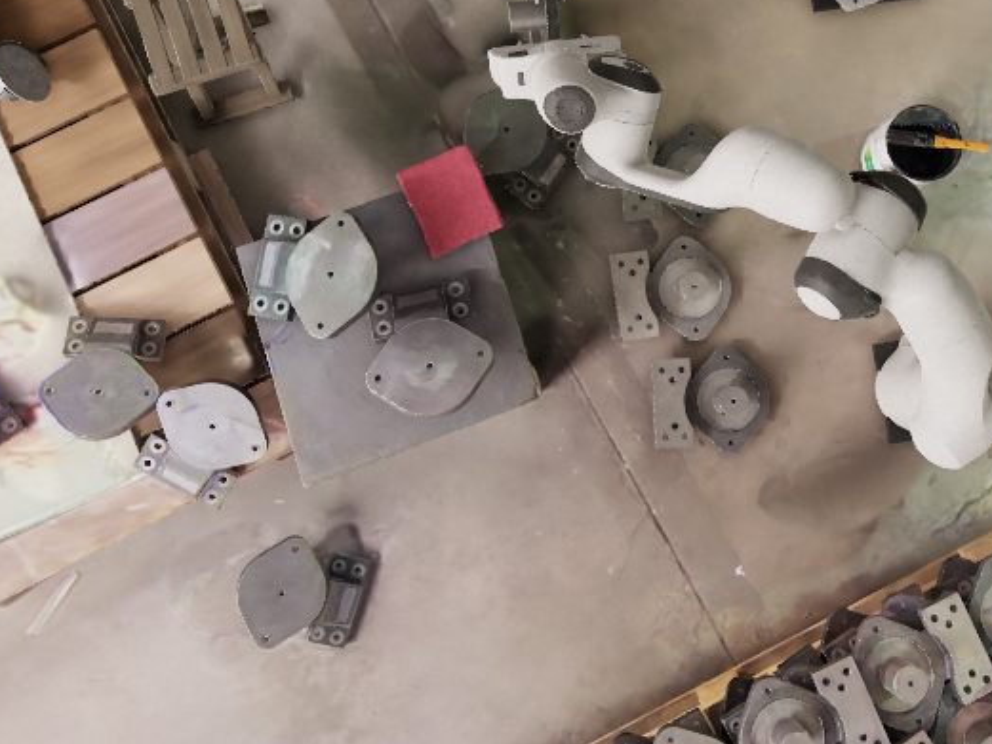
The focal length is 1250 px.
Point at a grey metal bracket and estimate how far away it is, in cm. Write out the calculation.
Pixel: (431, 377)
Edges: (371, 366), (483, 339)
Span in pixels = √((483 - 371)² + (366 - 339)²) = 115 px
Real span ≈ 15.5 cm
Depth = focal length × real span / span in pixels = 1250 × 15.5 / 115 = 168.5 cm
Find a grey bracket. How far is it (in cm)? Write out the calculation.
Pixel: (296, 592)
Edges: (238, 578), (353, 615)
Span in pixels = √((353 - 238)² + (615 - 578)²) = 121 px
Real span ≈ 19.8 cm
Depth = focal length × real span / span in pixels = 1250 × 19.8 / 121 = 204.5 cm
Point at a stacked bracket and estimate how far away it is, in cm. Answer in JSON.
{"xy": [911, 689], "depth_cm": 175.5}
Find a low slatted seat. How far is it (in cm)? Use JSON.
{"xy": [231, 25], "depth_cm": 188.6}
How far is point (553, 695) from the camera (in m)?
2.054
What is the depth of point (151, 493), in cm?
194.1
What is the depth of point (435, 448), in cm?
208.4
